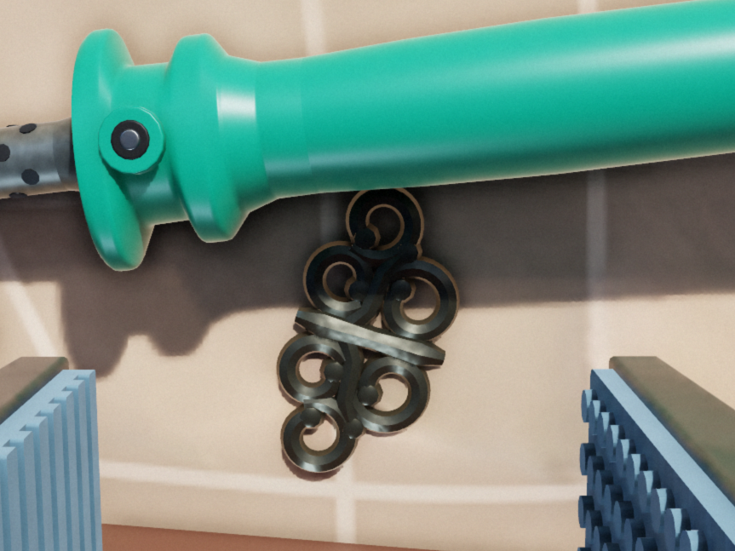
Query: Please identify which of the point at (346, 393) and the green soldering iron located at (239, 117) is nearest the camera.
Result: green soldering iron located at (239, 117)
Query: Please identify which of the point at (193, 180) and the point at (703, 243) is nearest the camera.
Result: point at (193, 180)
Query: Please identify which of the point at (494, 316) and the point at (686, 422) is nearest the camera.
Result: point at (686, 422)
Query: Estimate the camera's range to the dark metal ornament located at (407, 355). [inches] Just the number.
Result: 7.0
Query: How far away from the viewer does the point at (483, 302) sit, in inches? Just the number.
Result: 7.1
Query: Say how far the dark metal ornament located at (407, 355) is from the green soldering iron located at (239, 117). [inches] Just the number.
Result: 1.8
